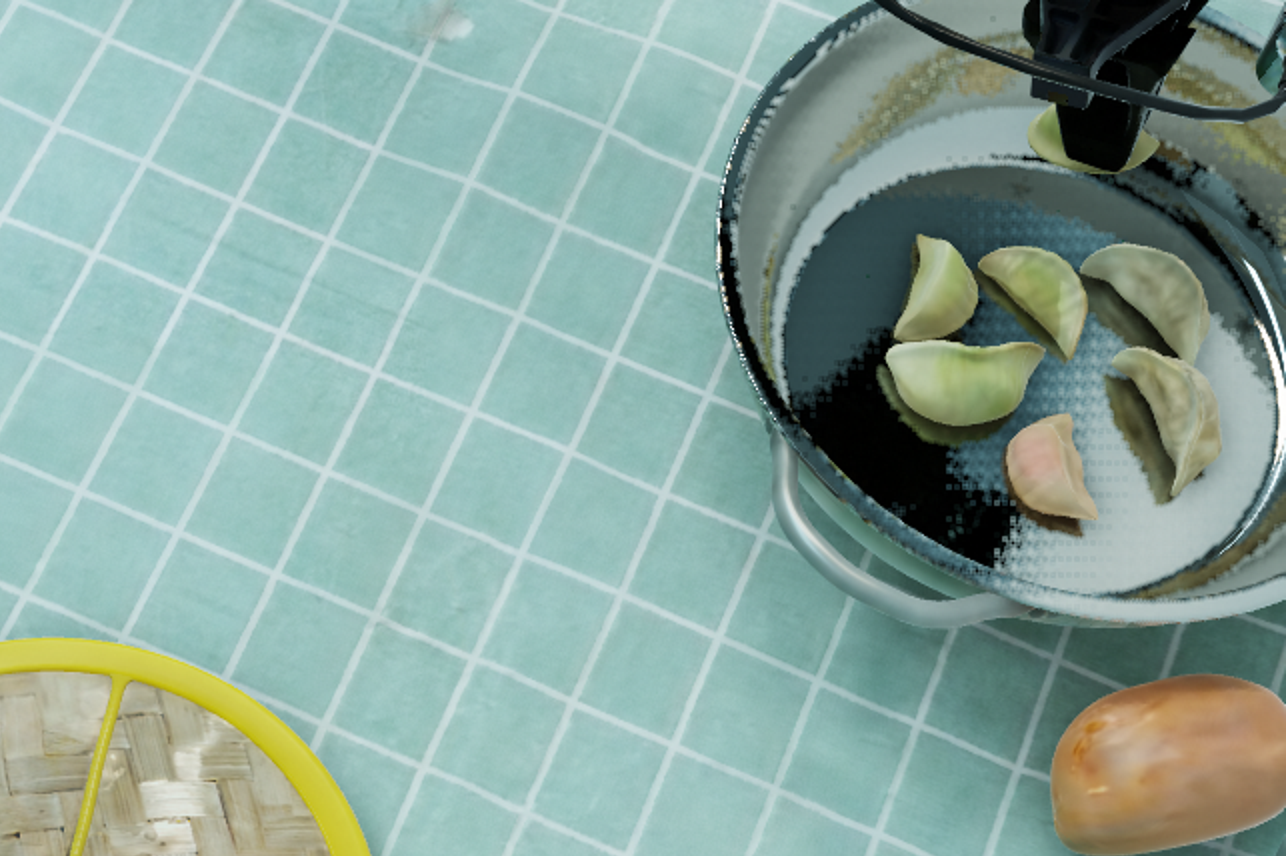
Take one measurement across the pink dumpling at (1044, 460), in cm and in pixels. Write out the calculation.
Physical size ≈ 3.6 cm
Edge pixels: (1034, 423), (1059, 515)
Size in pixels = √((1059 − 1034)² + (515 − 423)²) = 95 px
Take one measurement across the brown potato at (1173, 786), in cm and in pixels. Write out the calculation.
Physical size ≈ 6.1 cm
Edge pixels: (1155, 680), (1183, 845)
Size in pixels = √((1183 − 1155)² + (845 − 680)²) = 167 px
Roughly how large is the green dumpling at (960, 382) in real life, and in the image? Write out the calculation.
Physical size ≈ 4.9 cm
Edge pixels: (894, 381), (1025, 384)
Size in pixels = √((1025 − 894)² + (384 − 381)²) = 131 px
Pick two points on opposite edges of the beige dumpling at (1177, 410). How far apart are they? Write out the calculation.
Physical size ≈ 4.9 cm
Edge pixels: (1150, 350), (1204, 467)
Size in pixels = √((1204 − 1150)² + (467 − 350)²) = 129 px
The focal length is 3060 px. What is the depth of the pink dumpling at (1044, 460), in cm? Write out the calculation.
Distance = focal length × physical size / size in pixels = 3060 × 3.6 / 95 = 116.0 cm
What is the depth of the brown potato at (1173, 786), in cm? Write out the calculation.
Distance = focal length × physical size / size in pixels = 3060 × 6.1 / 167 = 111.8 cm
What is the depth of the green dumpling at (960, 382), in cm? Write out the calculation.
Distance = focal length × physical size / size in pixels = 3060 × 4.9 / 131 = 114.5 cm
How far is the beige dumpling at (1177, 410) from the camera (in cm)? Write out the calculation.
Distance = focal length × physical size / size in pixels = 3060 × 4.9 / 129 = 116.2 cm
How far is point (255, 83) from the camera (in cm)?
121.4
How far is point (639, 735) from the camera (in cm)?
110.0
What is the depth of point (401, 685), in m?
1.102
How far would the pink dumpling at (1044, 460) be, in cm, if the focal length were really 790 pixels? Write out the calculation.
Distance = focal length × physical size / size in pixels = 790 × 3.6 / 95 = 29.9 cm
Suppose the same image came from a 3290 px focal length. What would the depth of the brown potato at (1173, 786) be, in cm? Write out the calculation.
Distance = focal length × physical size / size in pixels = 3290 × 6.1 / 167 = 120.2 cm
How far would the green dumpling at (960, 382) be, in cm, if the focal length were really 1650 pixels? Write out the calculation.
Distance = focal length × physical size / size in pixels = 1650 × 4.9 / 131 = 61.7 cm
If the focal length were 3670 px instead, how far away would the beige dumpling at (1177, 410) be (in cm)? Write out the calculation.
Distance = focal length × physical size / size in pixels = 3670 × 4.9 / 129 = 139.4 cm
